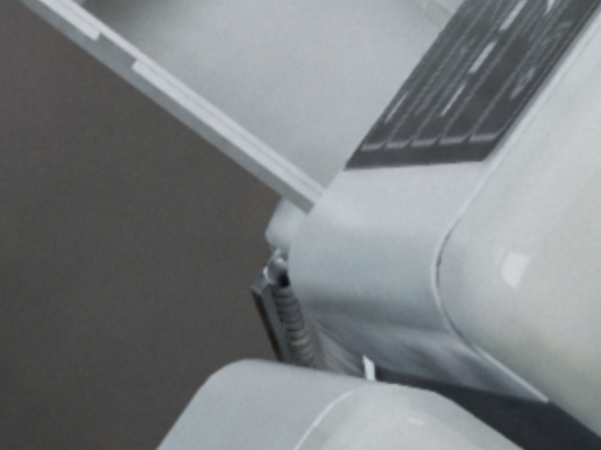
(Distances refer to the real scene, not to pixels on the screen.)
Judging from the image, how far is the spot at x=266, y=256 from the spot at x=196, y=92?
roughly 0.86 meters
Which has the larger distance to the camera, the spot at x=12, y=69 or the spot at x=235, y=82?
My answer is the spot at x=12, y=69.
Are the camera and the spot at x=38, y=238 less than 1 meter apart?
no
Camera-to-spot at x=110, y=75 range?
The spot at x=110, y=75 sits about 2.01 meters away.
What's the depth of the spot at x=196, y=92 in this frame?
I'd estimate 1.14 meters.
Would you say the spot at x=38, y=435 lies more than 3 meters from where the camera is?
no
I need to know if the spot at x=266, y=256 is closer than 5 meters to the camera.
yes
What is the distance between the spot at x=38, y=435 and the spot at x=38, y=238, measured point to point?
Around 0.08 meters, point to point.
